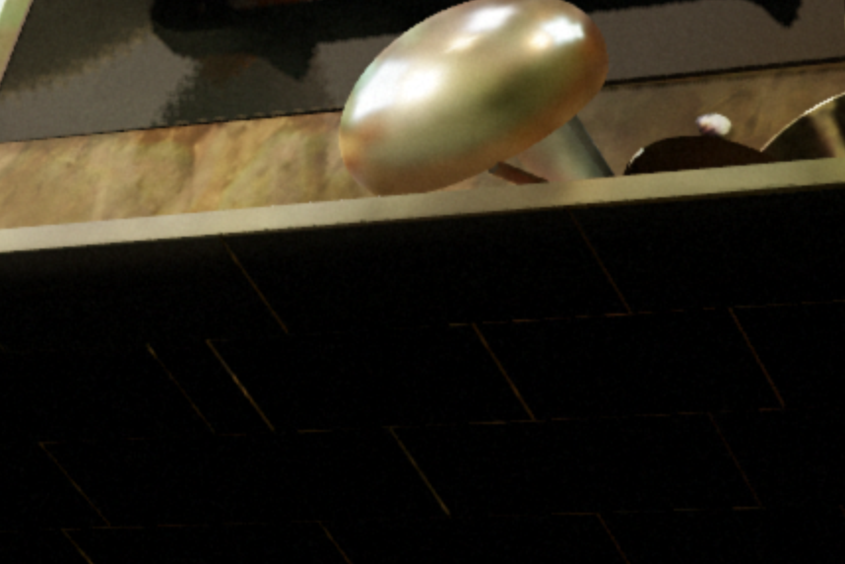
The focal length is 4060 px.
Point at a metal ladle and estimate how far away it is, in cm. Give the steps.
Location: (517, 70)
Edge pixels: (346, 103), (604, 81)
Span in pixels = √((604 − 346)² + (103 − 81)²) = 259 px
True span ≈ 7.8 cm
Distance from the camera = focal length × true span ÷ span in pixels = 4060 × 7.8 ÷ 259 = 122.3 cm
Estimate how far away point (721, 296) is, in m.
1.16
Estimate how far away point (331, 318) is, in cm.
122.3
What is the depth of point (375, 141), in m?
1.20
